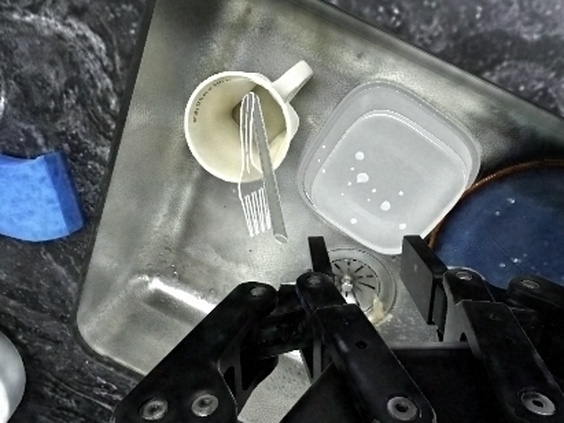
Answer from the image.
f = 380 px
i need the depth for the clear plastic container near 356,168
Options: 875 mm | 567 mm | 367 mm
Answer: 367 mm
Out of the spot at pixel 100,199 and the spot at pixel 394,298, which one is the farther away?
Options: the spot at pixel 394,298 | the spot at pixel 100,199
Answer: the spot at pixel 394,298
how far the fork near 249,184 from the clear plastic container near 356,168
Options: 178 mm | 69 mm | 43 mm | 111 mm
Answer: 111 mm
Is the spot at pixel 6,319 nearer than 800 mm to the camera or not?
Options: No | Yes
Answer: Yes
